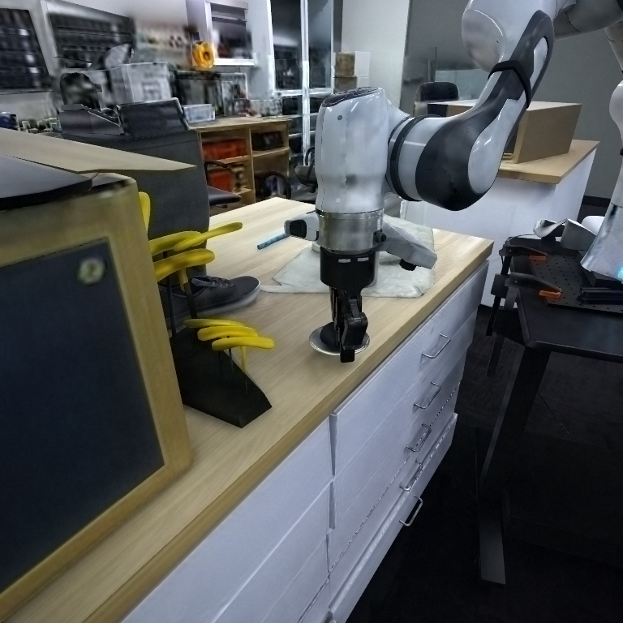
What's the camera's distance to the drawer near x=279, y=512, in centimetres? No need to be exact.
58 centimeters

How far into the scene is the spot at pixel x=311, y=264, counting from the camera, in centimetres? No need to be exact.
101 centimeters

What is the distance between the camera and the spot at pixel x=247, y=611, in centimetres? No need to be exact.
59 centimeters

